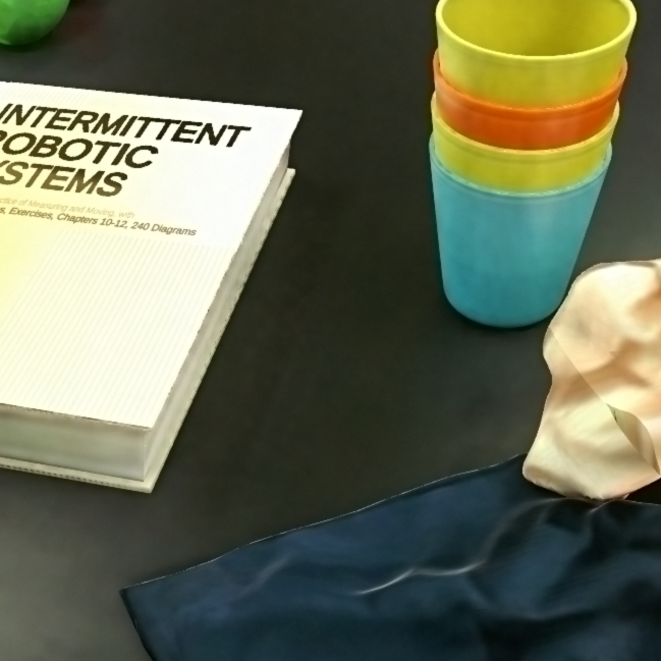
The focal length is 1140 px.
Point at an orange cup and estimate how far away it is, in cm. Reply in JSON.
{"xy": [527, 128], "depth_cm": 44.5}
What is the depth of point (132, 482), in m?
0.48
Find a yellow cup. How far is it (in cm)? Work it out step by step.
Pixel: (567, 61)
Edge pixels: (437, 38), (630, 38)
Size in pixels = 630 - 437 = 193 px
True size: about 7.3 cm
Depth = focal length * true size / size in pixels = 1140 * 7.3 / 193 = 43.1 cm
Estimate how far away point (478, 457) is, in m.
0.48
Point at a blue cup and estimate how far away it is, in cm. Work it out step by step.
Pixel: (490, 280)
Edge pixels: (437, 227), (584, 236)
Size in pixels = sqrt((584 - 437)^2 + (236 - 227)^2) = 147 px
True size: about 6.4 cm
Depth = focal length * true size / size in pixels = 1140 * 6.4 / 147 = 49.6 cm
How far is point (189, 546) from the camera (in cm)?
45.5
